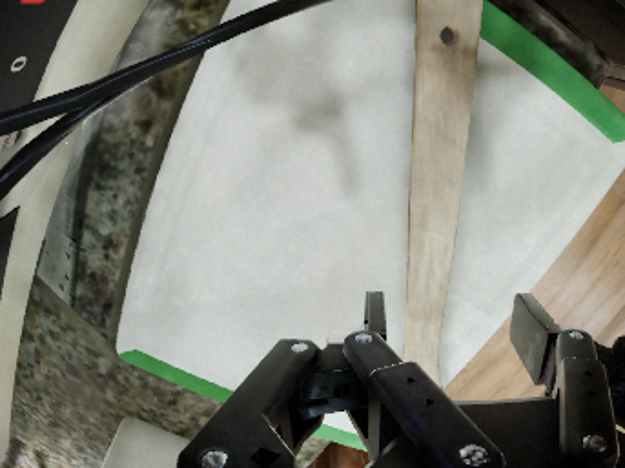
**Question:** Tell me whether the jaws would still fall short of point 28,321 once pushed 30 mm along their axis. Return a boolean.
**Answer:** True

**Question:** Robot, how far are your fingertips from the wooden slotted spatula near 434,159? Answer in millimetres.
**Answer:** Approximately 65 mm.

**Question:** What is the distance between the camera and point 175,374? Answer in millimetres.
**Answer:** Approximately 243 mm.

**Question:** Where does point 108,368 sit, left or right, with respect to the gripper?
**Answer:** Left.

**Question:** How much should the claw move across and up or down to aim at point 175,374? Answer in millimetres.
**Answer:** 157 mm left; 72 mm down.

**Question:** Question for the scene: gripper goes 41 mm ahead in its facing direction — is point 108,368 still beyond it? Return a boolean.
**Answer:** True

